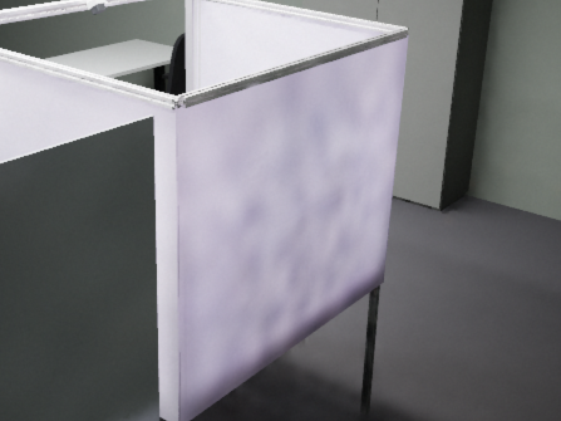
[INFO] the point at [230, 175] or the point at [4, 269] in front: The point at [4, 269].
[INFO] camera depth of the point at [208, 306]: 2.72 m.
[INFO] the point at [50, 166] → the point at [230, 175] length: 0.70 m.
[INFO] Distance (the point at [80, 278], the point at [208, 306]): 0.58 m.
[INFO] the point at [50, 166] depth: 2.05 m.
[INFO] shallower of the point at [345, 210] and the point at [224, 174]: The point at [224, 174].
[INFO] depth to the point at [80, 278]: 2.22 m.
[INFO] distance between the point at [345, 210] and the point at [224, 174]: 0.79 m.
